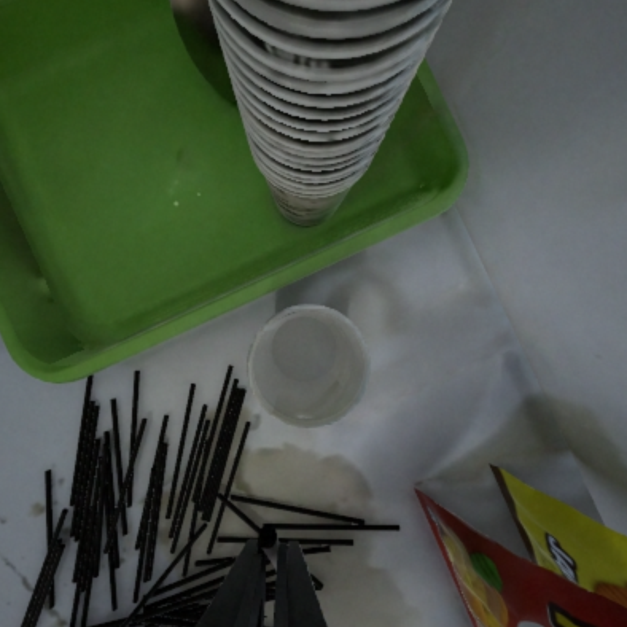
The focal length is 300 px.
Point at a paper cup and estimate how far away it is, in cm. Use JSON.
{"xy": [307, 344], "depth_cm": 24.8}
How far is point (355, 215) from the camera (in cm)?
25.2
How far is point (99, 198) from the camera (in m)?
0.254
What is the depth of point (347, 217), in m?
0.252
